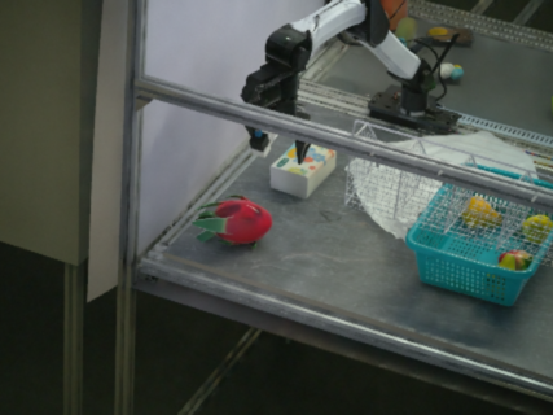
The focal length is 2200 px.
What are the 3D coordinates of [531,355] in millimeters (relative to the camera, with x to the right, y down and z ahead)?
(488, 284, 4206)

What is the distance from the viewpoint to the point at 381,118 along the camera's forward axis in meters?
4.944

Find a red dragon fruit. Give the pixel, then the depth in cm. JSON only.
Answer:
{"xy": [238, 227], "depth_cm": 441.7}

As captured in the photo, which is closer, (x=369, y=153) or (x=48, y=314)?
(x=369, y=153)

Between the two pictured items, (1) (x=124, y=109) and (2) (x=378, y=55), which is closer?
(1) (x=124, y=109)

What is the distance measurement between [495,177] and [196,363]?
1.585 metres

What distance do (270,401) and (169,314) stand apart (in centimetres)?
42.4

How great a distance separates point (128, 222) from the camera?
437.6cm

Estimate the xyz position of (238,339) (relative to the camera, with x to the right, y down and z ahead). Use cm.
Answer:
(-9.4, 32.8, 548.4)

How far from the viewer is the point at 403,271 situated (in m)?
4.420

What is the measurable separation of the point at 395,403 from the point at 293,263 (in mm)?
981

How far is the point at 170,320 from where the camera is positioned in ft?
18.149

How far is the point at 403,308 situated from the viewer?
4.313m

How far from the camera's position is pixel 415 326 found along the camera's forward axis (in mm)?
4263

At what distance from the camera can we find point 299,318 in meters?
4.320

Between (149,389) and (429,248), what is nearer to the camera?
(429,248)

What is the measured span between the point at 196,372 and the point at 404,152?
1.470 metres

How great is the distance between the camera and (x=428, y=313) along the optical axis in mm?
4303
